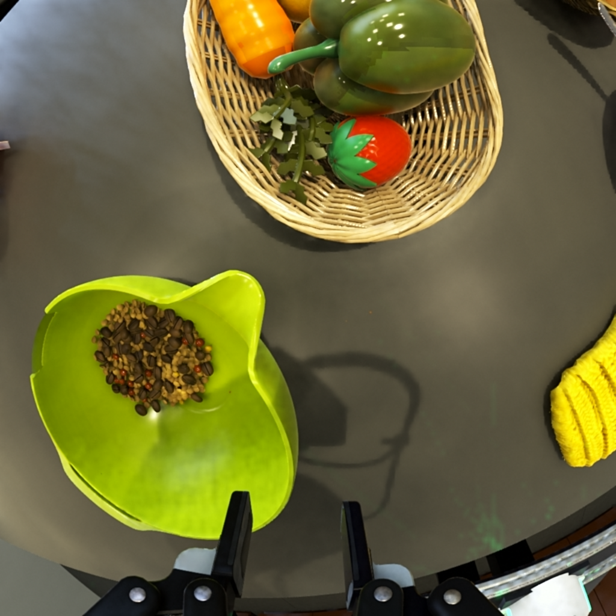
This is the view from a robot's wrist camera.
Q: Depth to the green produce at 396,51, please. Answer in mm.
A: 94 mm
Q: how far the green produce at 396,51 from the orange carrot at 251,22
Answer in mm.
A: 84 mm
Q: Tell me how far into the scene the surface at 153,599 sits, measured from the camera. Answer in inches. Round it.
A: 2 in
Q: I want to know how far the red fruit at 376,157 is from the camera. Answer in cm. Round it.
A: 15 cm
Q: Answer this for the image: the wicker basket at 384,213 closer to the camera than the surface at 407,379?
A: yes
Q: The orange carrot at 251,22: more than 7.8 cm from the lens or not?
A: yes
